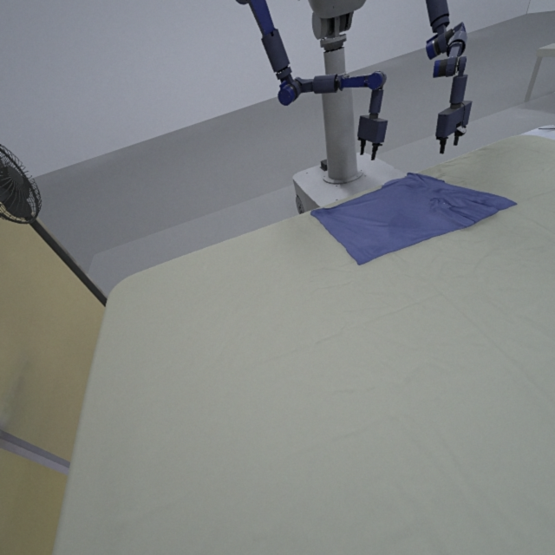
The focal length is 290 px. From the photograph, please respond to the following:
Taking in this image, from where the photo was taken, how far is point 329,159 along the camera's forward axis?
5.640ft

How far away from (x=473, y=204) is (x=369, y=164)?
0.929 meters

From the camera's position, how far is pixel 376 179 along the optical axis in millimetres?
1688

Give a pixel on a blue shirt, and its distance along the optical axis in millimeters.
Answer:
[383, 212], 1135 millimeters

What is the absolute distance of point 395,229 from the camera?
1.045 metres

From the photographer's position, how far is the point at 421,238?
0.980 meters

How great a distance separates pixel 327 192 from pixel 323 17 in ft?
2.527

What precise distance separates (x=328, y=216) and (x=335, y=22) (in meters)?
0.890

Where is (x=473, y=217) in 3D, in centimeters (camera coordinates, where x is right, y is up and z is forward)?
(66.9, 20.6, 99.2)

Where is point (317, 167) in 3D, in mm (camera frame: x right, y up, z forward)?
(276, 750, 1984)

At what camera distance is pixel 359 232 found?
3.530ft

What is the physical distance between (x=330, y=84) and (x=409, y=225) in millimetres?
659

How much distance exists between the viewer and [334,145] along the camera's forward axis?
1.635 meters

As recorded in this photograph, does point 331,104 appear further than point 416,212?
Yes

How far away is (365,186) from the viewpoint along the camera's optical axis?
1.650 m

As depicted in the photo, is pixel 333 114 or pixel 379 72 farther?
pixel 333 114

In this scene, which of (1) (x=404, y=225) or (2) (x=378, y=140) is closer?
(1) (x=404, y=225)

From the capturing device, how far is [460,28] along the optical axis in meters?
1.172
